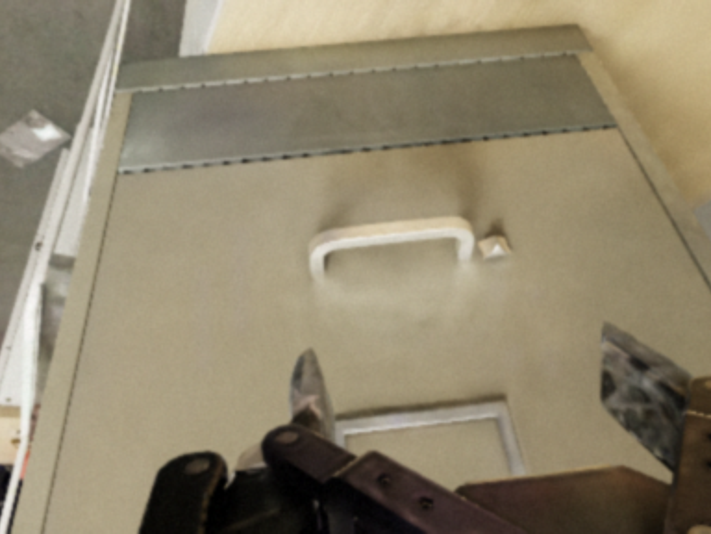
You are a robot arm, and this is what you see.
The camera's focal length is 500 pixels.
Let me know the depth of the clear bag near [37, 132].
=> The distance between the camera and the clear bag near [37, 132] comes out to 151.4 cm.
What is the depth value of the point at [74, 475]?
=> The distance from the camera to the point at [74, 475] is 23.3 cm.
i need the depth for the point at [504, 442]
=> Seen from the camera, the point at [504, 442] lies at a depth of 23.6 cm.
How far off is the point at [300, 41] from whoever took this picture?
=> The distance between the lens and the point at [300, 41] is 40.9 cm.
